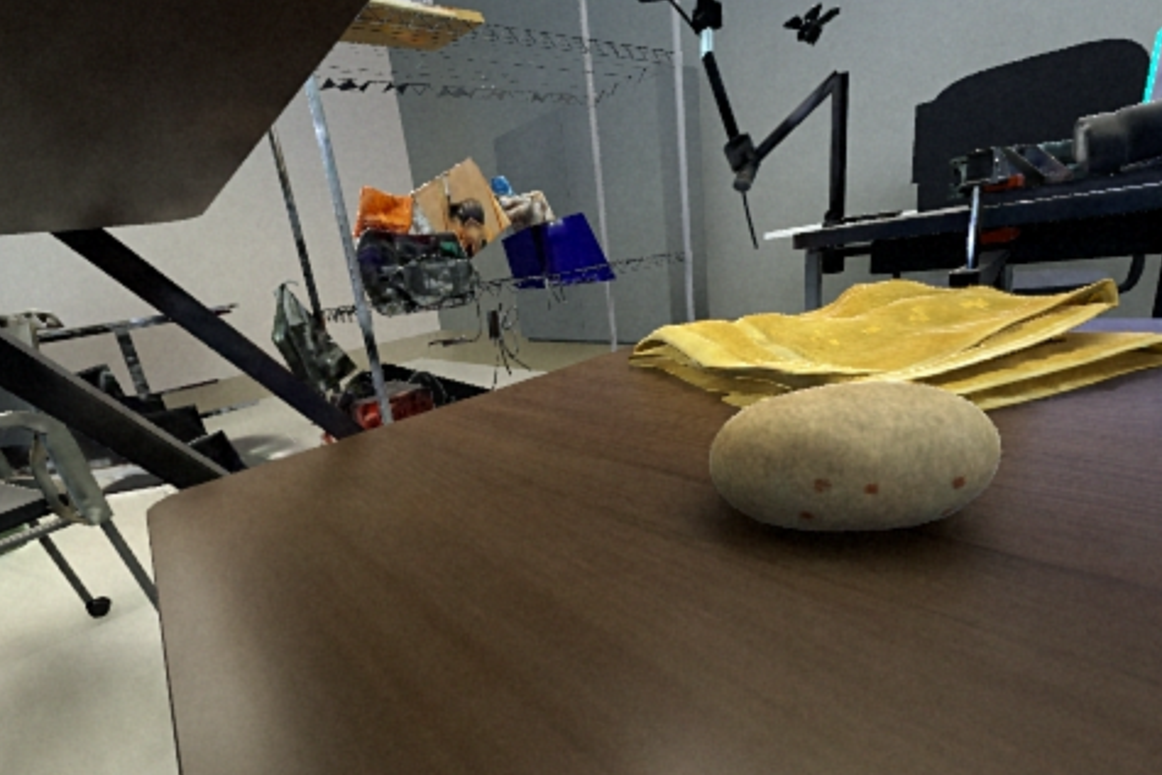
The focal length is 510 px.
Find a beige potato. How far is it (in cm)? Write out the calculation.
Pixel: (784, 458)
Endpoints: (854, 381), (854, 529)
Size in the image = 529 − 381 = 148 px
Real size ≈ 3.6 cm
Depth = focal length × real size ÷ size in the image = 510 × 3.6 ÷ 148 = 12.4 cm
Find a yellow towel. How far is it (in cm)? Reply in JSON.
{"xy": [906, 345], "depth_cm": 23.1}
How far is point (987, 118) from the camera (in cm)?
146.7
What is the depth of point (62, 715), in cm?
109.3
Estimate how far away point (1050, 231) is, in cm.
46.5
